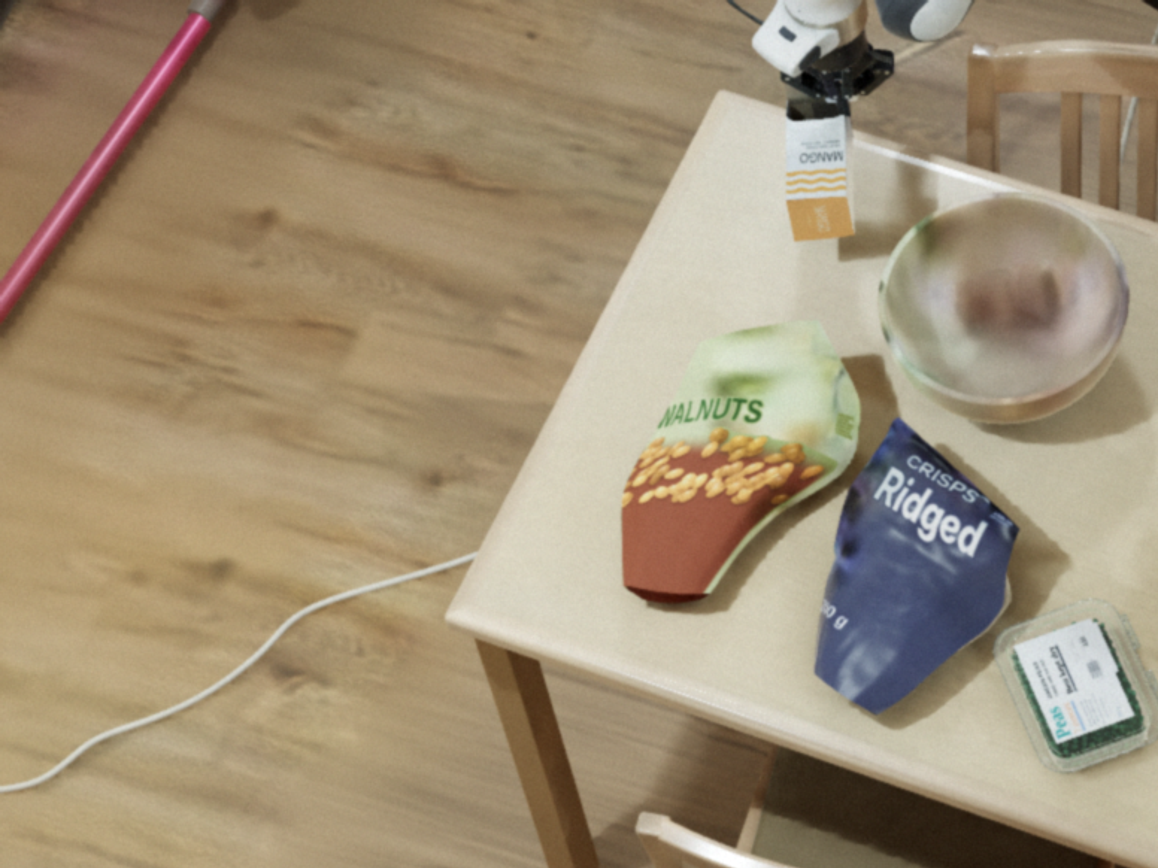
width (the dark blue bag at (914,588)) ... 20 cm
